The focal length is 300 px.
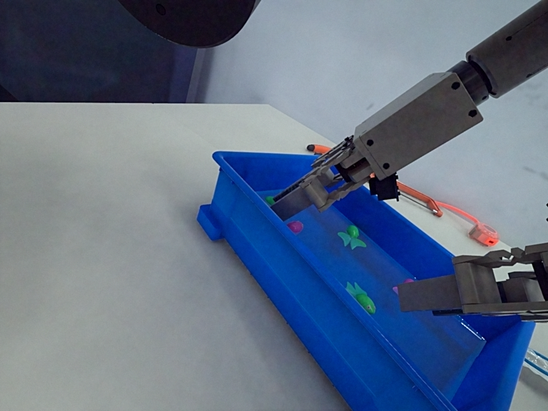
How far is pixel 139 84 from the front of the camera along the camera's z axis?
3.945ft

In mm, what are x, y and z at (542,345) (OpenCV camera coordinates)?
(362, 189, 399)

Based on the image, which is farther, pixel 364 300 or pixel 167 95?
pixel 167 95

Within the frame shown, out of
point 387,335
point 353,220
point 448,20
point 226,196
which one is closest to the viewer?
point 387,335

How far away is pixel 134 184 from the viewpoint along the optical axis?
0.351 metres

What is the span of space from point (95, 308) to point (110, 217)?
0.104 meters

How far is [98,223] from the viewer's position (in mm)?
284

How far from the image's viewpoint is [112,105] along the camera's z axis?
50.0 cm

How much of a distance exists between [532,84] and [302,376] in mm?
717

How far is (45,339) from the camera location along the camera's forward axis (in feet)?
0.625

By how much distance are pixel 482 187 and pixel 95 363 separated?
0.786 metres

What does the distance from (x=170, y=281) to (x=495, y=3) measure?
781mm

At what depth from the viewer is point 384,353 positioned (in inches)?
7.64

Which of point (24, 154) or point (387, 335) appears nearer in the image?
point (387, 335)

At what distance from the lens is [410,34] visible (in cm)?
67.6

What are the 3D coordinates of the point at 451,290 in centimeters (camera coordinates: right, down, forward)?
(11.5, 5.5, 19.2)

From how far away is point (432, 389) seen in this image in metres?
0.164
